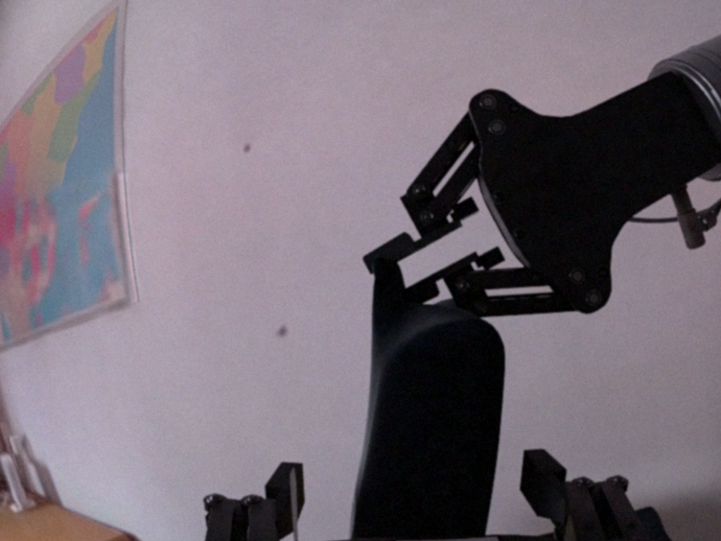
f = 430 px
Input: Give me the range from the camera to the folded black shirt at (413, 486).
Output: 0.098 metres
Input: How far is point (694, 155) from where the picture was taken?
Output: 0.127 metres
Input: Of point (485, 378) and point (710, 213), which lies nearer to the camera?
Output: point (485, 378)
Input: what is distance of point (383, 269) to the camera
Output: 0.155 metres
